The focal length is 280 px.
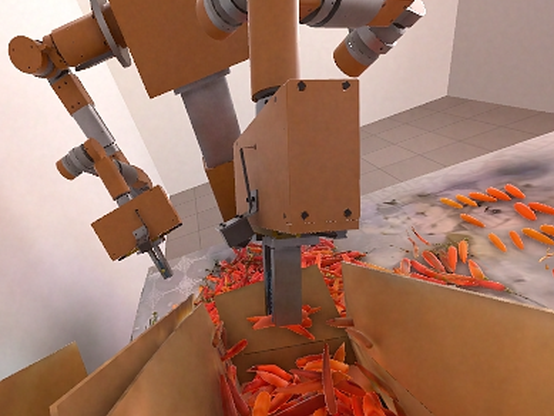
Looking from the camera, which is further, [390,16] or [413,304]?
[390,16]

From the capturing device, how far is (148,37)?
61.5cm

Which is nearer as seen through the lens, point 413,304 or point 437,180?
point 413,304

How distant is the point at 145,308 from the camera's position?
0.589 meters

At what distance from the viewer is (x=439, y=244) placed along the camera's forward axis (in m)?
0.624

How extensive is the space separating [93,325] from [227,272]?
2.110ft

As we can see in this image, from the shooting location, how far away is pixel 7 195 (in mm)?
662

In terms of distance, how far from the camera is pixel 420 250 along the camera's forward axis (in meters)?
0.623

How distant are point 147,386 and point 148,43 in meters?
0.710

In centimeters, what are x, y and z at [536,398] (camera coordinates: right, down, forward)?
(9.2, 7.3, 12.7)

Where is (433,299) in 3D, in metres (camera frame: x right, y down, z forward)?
(0.081, 0.054, 0.181)

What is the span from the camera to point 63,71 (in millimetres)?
670

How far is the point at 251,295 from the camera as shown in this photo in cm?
34.4

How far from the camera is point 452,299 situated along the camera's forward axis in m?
0.167

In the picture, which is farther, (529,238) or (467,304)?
(529,238)

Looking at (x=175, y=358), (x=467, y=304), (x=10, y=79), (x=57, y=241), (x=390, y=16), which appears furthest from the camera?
(x=10, y=79)

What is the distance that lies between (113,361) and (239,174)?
0.209 meters

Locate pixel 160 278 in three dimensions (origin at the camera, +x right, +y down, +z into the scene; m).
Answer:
(-0.316, 0.187, 0.671)

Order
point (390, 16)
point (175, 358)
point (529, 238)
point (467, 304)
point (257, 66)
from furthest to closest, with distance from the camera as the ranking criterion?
1. point (529, 238)
2. point (390, 16)
3. point (257, 66)
4. point (175, 358)
5. point (467, 304)

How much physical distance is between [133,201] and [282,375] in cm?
40.5

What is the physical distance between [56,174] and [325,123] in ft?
3.877

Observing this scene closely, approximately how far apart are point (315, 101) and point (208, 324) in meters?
0.242

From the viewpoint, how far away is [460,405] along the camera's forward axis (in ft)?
0.545
